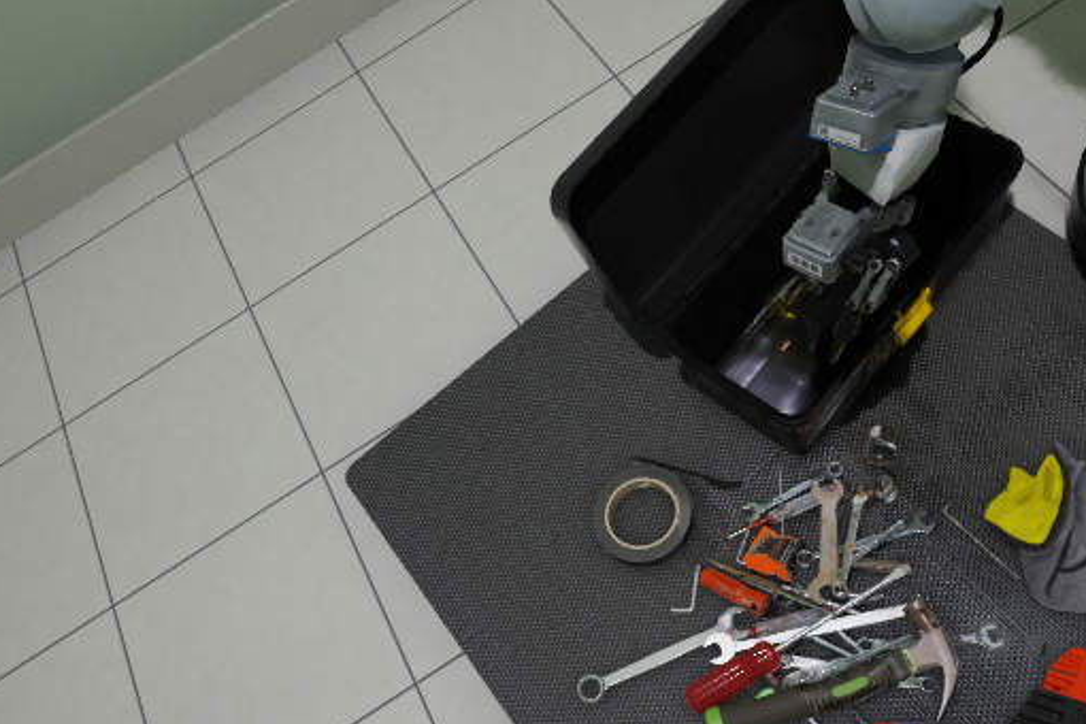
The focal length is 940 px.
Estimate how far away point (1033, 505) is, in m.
0.896
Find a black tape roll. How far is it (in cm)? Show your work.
Pixel: (650, 473)
Opposite edges: (591, 516), (693, 516)
Size in pixels = 693 - 591 = 102 px
True size ≈ 11.0 cm
Depth = focal length · true size / size in pixels = 940 · 11.0 / 102 = 101.4 cm
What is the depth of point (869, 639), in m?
0.896
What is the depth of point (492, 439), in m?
1.103
